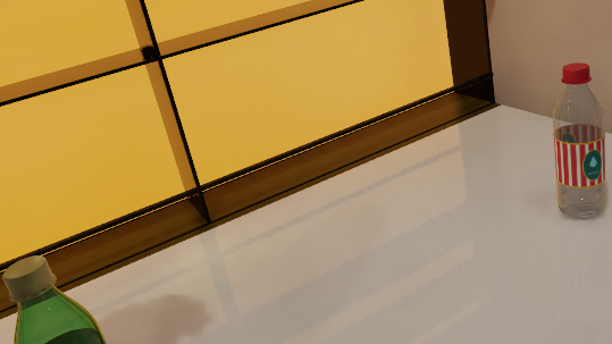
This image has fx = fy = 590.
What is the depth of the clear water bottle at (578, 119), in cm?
74.5
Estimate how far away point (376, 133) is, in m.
1.133
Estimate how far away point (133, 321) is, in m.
0.717
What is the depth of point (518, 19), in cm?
103.6
